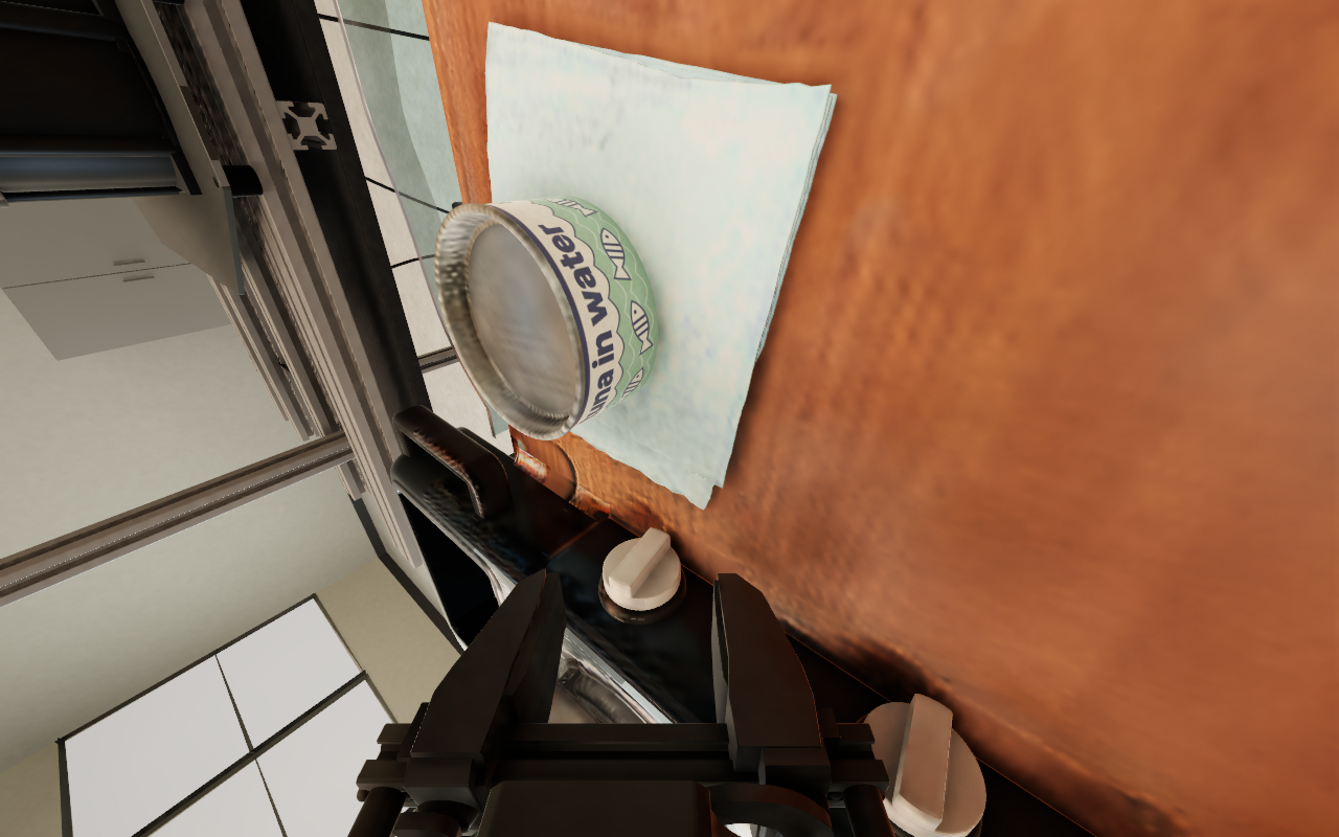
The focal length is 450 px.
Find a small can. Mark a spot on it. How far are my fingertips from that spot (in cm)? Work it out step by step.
Where the fingertips would meet: pixel (637, 597), depth ≈ 13.0 cm
Small can: pixel (570, 302), depth ≈ 10.3 cm
Forward = object depth - fingertip depth = 10.3 - 13.0 = -2.7 cm
Right of the fingertips ≈ -1.3 cm
Down from the fingertips ≈ -7.8 cm
Total distance = sqrt(forward^2 + right^2 + down^2) = sqrt((-2.7)^2 + (-1.3)^2 + (-7.8)^2) = 8.4 cm
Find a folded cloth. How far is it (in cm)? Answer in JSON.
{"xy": [674, 193], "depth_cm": 10.6}
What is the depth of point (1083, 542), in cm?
8.5
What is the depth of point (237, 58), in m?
0.202
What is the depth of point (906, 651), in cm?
12.3
